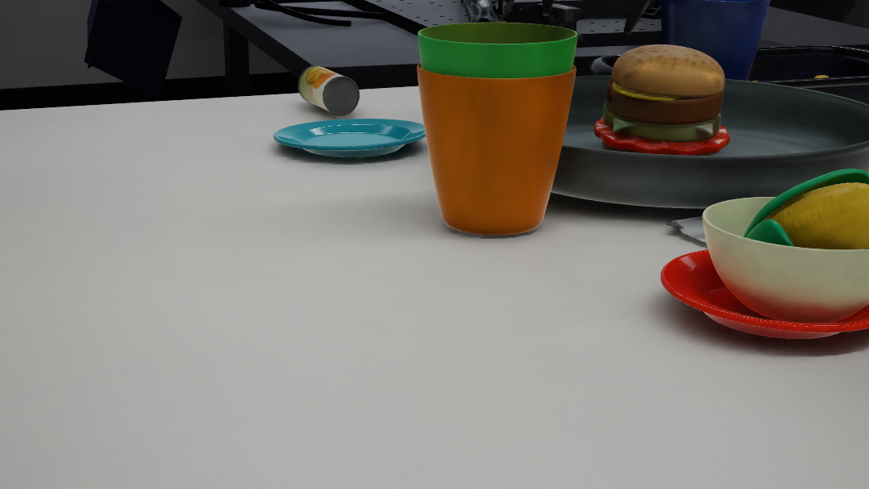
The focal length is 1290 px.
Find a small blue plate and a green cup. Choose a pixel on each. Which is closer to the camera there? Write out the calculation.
Small blue plate: at (345, 143), depth ≈ 82.9 cm
Green cup: at (453, 43), depth ≈ 60.0 cm
Compare the depths: 60.0 < 82.9
Closer: green cup
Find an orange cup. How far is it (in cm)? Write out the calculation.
Location: (477, 168)
Edges: (427, 148), (560, 150)
Span in the image = √((560 - 427)² + (150 - 148)²) = 133 px
Actual span ≈ 6.6 cm
Distance from the camera = focal length · actual span / span in the image = 1290 · 6.6 / 133 = 64.0 cm
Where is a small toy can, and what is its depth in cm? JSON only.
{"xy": [320, 85], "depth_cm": 92.4}
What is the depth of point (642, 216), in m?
0.68
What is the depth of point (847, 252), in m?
0.48
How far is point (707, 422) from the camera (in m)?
0.43
